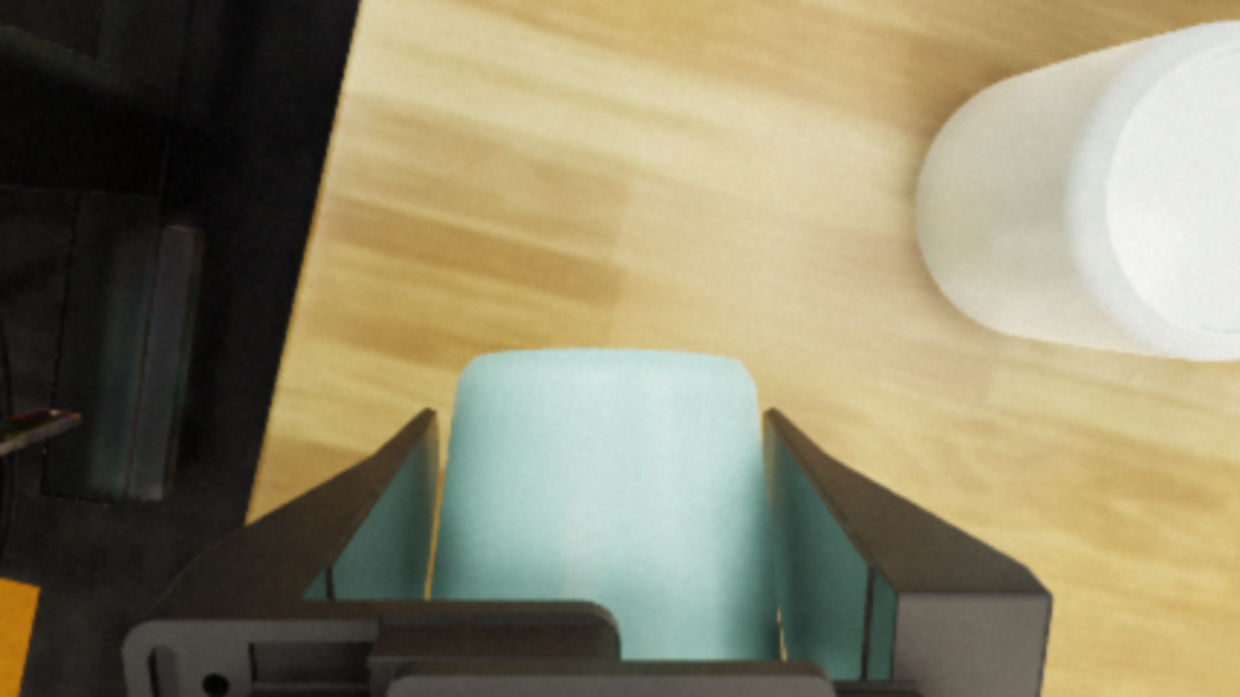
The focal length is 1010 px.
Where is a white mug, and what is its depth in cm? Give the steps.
Position in the image: (1068, 177)
Opposite edges: (1127, 44), (1127, 352)
Span in pixels = 352 − 44 = 308 px
Real span ≈ 6.4 cm
Depth = focal length × real span / span in pixels = 1010 × 6.4 / 308 = 21.0 cm
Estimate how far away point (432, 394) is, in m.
0.27
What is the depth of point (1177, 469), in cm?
30.3
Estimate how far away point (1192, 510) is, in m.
0.30
